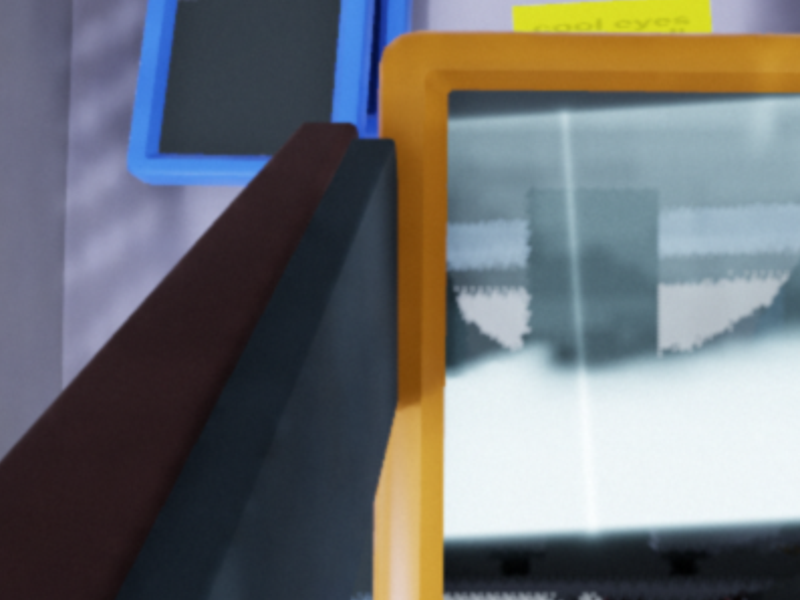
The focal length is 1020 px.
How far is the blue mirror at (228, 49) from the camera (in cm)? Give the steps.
Physical size ≈ 4.2 cm
Edge pixels: (143, 43), (370, 59)
Apparent size = √((370 - 143)² + (59 - 43)²) = 228 px
Distance from the camera = focal length × physical size / apparent size = 1020 × 4.2 / 228 = 18.8 cm
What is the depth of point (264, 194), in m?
0.06
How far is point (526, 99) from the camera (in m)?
0.08
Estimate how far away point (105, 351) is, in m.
0.05
